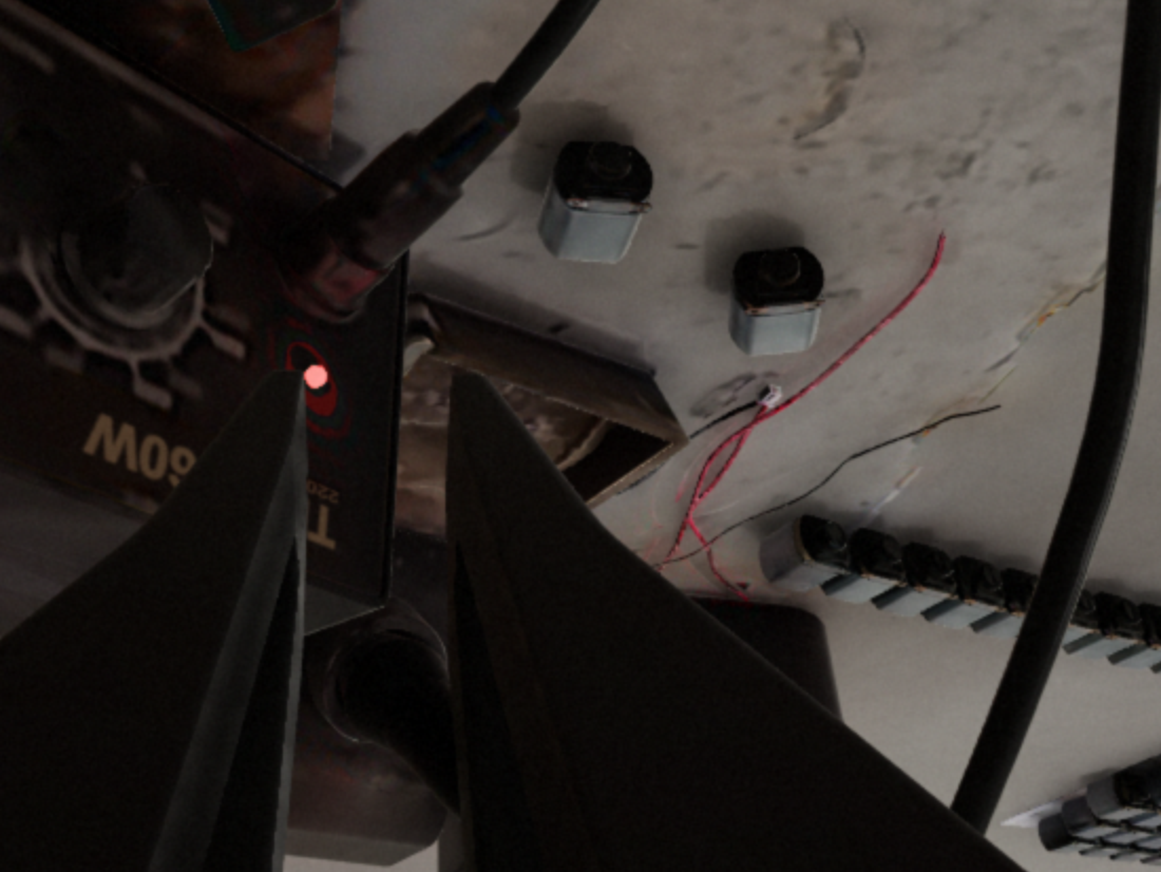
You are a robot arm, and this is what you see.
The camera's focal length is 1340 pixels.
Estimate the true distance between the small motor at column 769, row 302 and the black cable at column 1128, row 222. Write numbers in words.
Eleven centimetres.
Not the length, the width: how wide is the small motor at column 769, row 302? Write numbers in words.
Two centimetres.
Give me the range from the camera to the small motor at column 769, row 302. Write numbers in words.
Twenty-eight centimetres.
